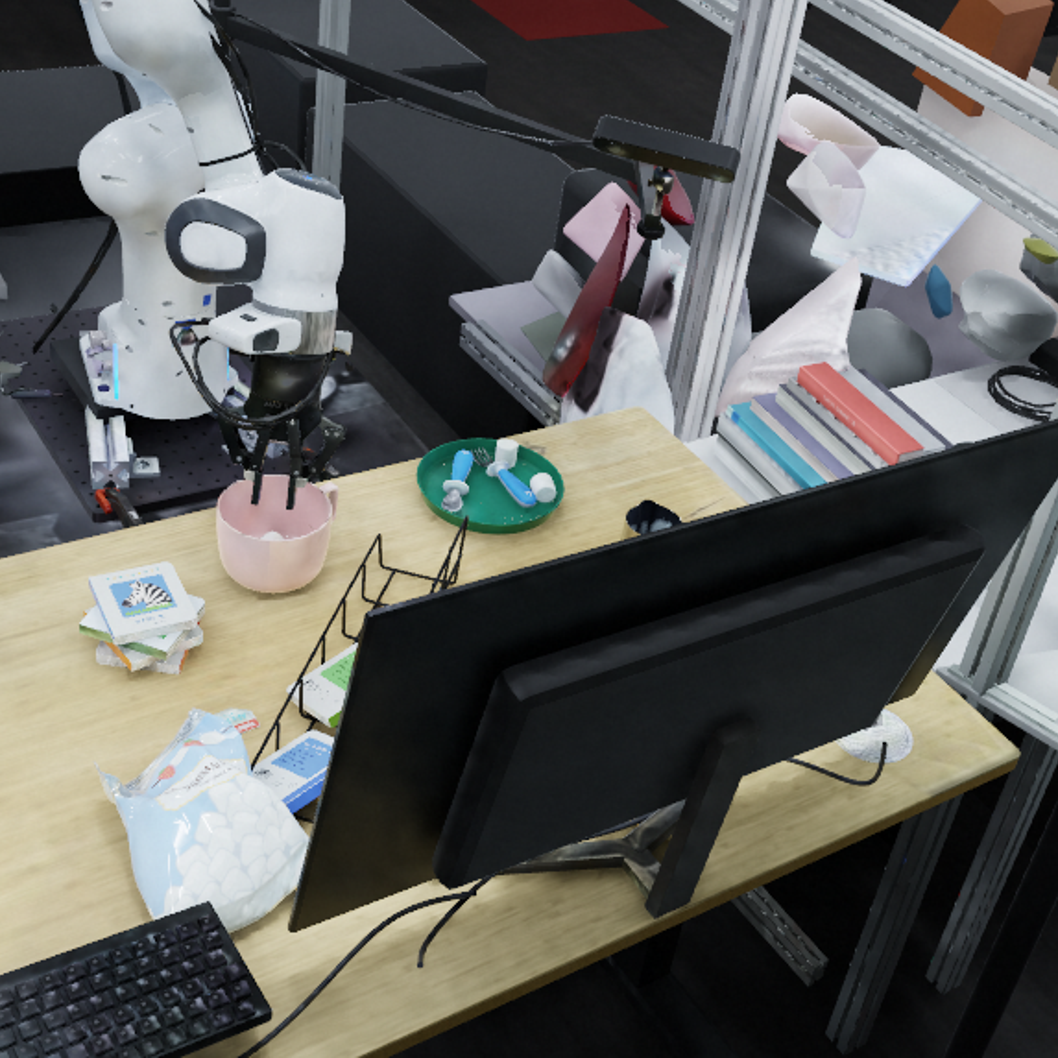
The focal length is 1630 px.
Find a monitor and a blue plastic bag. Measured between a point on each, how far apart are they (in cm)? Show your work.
Monitor: pixel (750, 619), depth ≈ 131.4 cm
Blue plastic bag: pixel (187, 850), depth ≈ 144.2 cm
Offset in the image plane ≈ 53.1 cm
Depth offset = 144.2 − 131.4 = 12.8 cm
Total distance = √(offset in the image plane² + depth offset²) = √(53.1² + 12.8²) = 54.6 cm
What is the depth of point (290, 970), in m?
1.442
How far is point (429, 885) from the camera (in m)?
1.544
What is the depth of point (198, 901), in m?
1.429
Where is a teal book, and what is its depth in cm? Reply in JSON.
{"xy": [752, 427], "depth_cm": 221.4}
